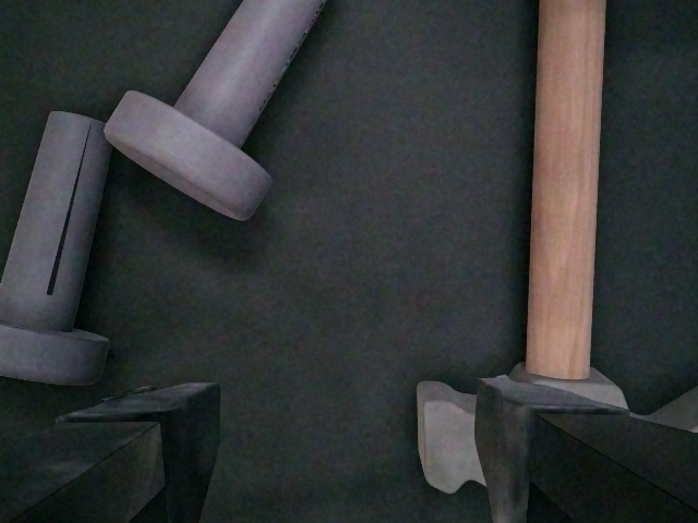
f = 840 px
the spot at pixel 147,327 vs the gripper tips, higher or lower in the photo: higher
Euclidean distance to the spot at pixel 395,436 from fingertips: 74 millimeters
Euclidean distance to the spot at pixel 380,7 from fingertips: 96 millimeters
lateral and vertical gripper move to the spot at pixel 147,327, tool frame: 47 millimeters to the left, 20 millimeters down
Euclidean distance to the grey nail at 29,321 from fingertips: 77 millimeters
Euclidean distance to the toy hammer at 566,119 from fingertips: 80 millimeters
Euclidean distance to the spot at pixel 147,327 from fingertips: 81 millimeters
